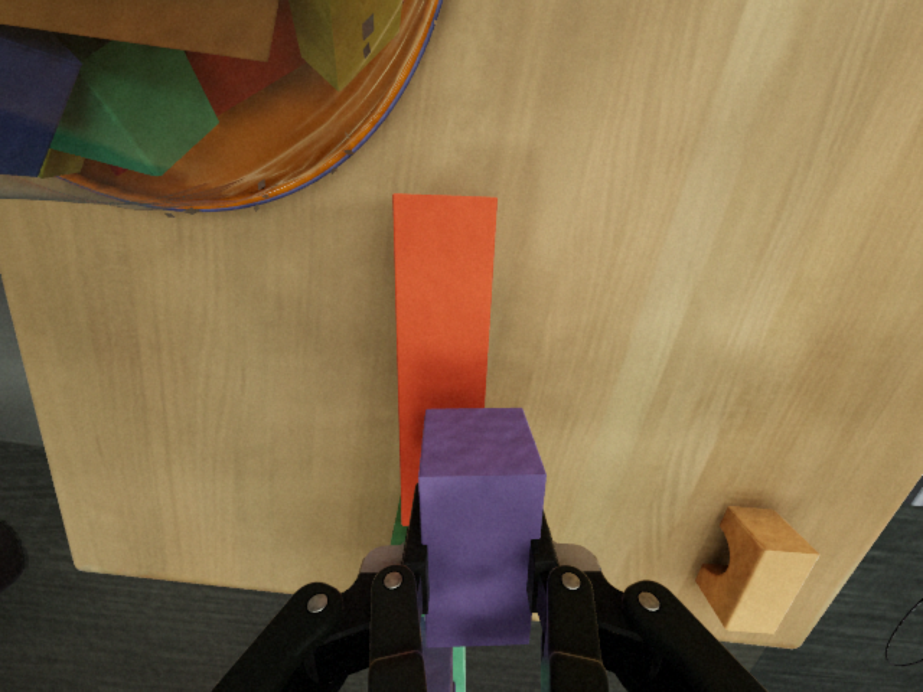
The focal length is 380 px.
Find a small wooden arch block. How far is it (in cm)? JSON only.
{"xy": [757, 549], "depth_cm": 24.4}
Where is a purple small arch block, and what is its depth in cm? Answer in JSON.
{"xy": [498, 467], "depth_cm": 11.2}
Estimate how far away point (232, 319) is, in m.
0.224
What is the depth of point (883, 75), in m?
0.183
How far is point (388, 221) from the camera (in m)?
0.205
